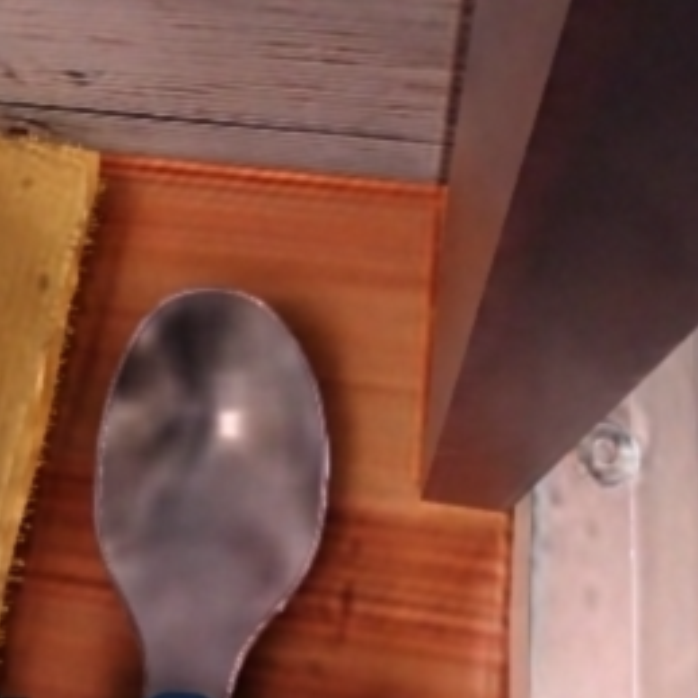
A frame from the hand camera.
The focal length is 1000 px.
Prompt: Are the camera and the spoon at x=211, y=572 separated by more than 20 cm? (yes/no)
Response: no

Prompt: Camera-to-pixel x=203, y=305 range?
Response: 13.4 cm

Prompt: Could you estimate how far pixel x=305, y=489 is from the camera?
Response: 13.3 cm

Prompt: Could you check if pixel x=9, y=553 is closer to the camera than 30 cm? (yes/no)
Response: yes

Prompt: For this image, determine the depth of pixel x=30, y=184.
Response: 13.9 cm

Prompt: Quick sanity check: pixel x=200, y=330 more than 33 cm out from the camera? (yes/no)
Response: no

